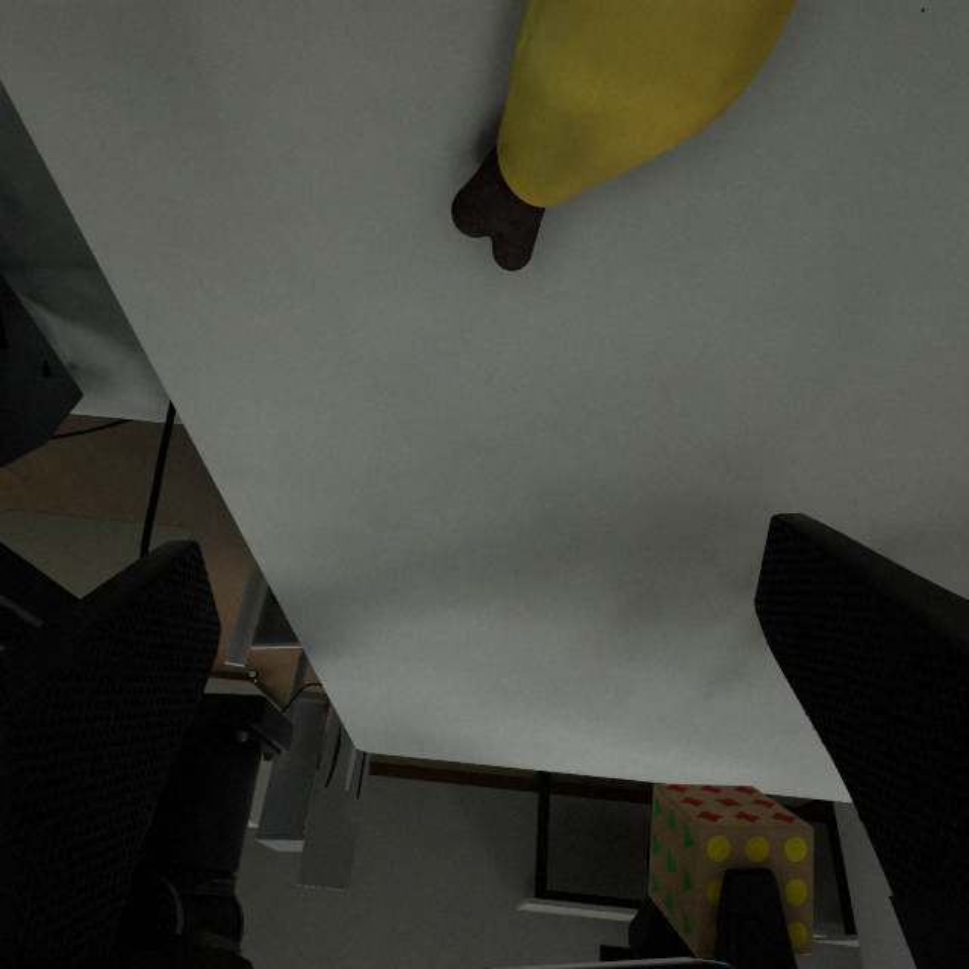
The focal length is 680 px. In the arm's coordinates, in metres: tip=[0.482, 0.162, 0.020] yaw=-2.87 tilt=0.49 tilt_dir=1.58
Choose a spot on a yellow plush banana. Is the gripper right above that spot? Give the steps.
Yellow plush banana: pixel (570, 137)
Spot straight below the gripper: (520, 241)
Error right in the image ≈ 0.010 m
Error up in the image ≈ 0.035 m
Image right, in the arm's axes = (cos(yaw), sin(yaw)) = (cos(-2.87), sin(-2.87)) = (-0.963, -0.268)
Image up, in the arm's axes = (-sin(yaw), cos(yaw)) = (0.268, -0.963)
Move = error right * image right + error up * image up = 0.010 * (-0.963, -0.268) + 0.035 * (0.268, -0.963) = (0.000, -0.036) m
New position = tip + move = (0.482, 0.162) + (0.000, -0.036) = (0.482, 0.126) m
Length of the move = sqrt(0.000^2 + (-0.036)^2) = 0.036 m
Lined up (within 0.02 m)? 0.036 >= 0.02, so no
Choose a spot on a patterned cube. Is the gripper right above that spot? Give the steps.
Patterned cube: pixel (688, 887)
Spot straight below the gripper: (520, 241)
Error right in the image ≈ 0.092 m
Error up in the image ≈ -0.249 m
Image right, in the arm's axes = (cos(yaw), sin(yaw)) = (cos(-2.87), sin(-2.87)) = (-0.963, -0.268)
Image up, in the arm's axes = (-sin(yaw), cos(yaw)) = (0.268, -0.963)
Move = error right * image right + error up * image up = 0.092 * (-0.963, -0.268) + (-0.249) * (0.268, -0.963) = (-0.155, 0.215) m
New position = tip + move = (0.482, 0.162) + (-0.155, 0.215) = (0.327, 0.377) m
Length of the move = sqrt((-0.155)^2 + 0.215^2) = 0.265 m
Lined up (within 0.02 m)? 0.265 >= 0.02, so no
